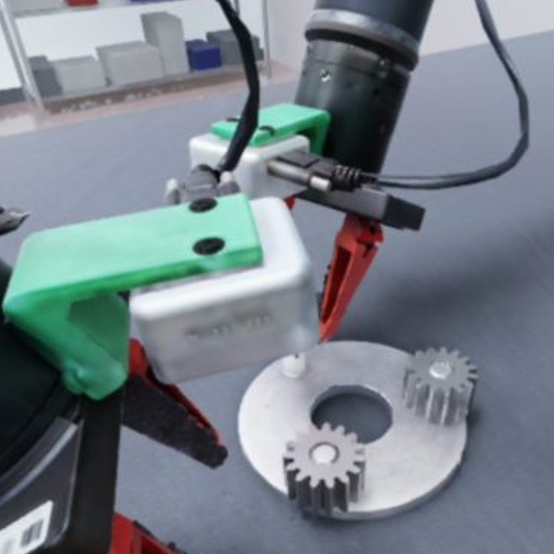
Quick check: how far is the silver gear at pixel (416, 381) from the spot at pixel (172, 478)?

15 cm

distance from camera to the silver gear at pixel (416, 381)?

31 cm

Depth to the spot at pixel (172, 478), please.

30 cm

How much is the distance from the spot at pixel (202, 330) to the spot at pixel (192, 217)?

3 cm

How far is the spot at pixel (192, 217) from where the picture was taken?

14 cm

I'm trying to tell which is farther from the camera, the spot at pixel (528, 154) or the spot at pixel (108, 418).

the spot at pixel (528, 154)

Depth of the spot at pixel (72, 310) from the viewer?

13 cm

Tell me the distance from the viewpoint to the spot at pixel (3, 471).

13 cm

